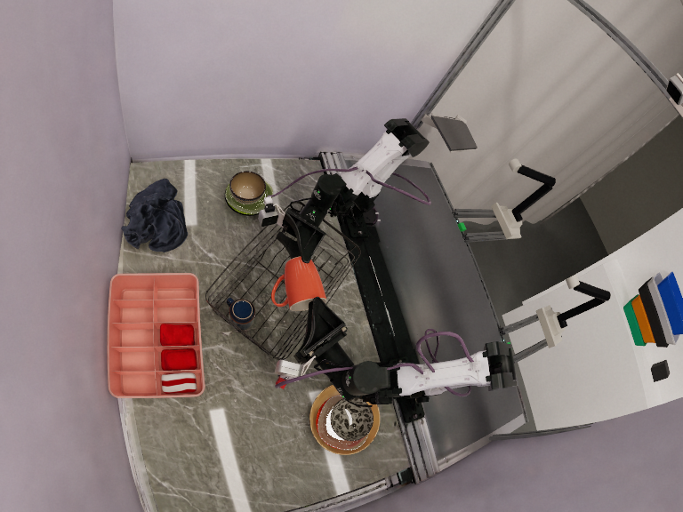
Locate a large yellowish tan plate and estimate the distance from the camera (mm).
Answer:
(373, 433), 812 mm

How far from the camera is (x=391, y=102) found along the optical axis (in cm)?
109.8

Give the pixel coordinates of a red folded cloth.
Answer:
[189,356]

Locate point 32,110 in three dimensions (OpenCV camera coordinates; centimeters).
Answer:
(-40.4, -19.0, 26.7)

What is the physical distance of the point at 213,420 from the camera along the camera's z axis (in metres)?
0.707

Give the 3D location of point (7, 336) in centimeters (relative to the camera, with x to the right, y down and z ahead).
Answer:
(-36.0, 8.7, 21.9)

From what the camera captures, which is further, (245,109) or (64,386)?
(245,109)

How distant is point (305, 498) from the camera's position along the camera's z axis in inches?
27.08

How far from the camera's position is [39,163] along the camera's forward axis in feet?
1.023

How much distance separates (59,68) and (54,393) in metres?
0.482

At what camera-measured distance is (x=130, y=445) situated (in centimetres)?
60.9

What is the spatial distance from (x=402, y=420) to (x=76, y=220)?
3.163 ft

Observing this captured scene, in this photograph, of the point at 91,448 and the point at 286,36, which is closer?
the point at 91,448

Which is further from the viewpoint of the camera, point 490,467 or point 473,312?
point 473,312

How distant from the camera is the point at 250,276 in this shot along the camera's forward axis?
91.7 cm

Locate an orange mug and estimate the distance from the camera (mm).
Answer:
[297,286], 676 mm

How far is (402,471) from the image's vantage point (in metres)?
0.814

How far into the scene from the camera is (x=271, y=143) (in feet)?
3.765

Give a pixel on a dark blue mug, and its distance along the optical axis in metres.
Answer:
[244, 308], 0.769 metres

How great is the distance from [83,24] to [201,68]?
421mm

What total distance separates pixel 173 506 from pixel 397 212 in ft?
3.926

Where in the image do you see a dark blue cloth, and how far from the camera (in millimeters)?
[167,214], 860 millimeters
